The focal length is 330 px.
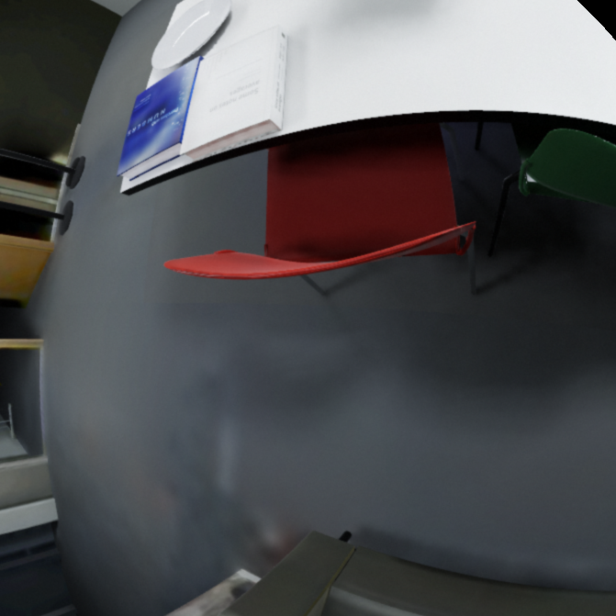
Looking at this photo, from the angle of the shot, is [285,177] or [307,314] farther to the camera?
[307,314]

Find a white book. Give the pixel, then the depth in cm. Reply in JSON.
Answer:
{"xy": [252, 86], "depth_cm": 43.1}

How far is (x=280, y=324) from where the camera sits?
1.266 m

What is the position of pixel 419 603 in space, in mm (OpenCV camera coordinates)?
(339, 750, 575)

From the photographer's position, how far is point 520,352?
0.874 m

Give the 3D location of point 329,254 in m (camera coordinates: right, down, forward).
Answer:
(0.048, -0.118, 0.720)

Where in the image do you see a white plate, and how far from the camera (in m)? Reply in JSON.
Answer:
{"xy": [196, 22], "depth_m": 0.592}

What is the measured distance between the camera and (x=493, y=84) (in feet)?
1.003

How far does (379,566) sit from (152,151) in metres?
1.209

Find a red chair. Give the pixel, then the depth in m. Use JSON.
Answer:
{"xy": [330, 175], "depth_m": 0.732}

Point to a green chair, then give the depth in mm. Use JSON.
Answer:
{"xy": [576, 171], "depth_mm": 322}

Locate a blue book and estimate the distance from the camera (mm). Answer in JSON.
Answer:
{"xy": [171, 98], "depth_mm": 523}

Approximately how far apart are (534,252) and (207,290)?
1333mm

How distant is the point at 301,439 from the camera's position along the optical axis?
1172mm

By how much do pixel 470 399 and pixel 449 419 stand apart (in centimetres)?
9.3

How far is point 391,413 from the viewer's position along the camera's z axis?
3.405 feet

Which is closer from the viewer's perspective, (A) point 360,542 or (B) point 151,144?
(B) point 151,144

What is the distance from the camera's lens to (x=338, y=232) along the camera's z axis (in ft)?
2.335

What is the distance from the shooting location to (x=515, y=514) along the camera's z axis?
2.579 feet

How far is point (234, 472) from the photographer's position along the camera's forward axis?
1292 mm

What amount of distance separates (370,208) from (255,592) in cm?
95.4

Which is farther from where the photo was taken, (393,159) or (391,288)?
(391,288)
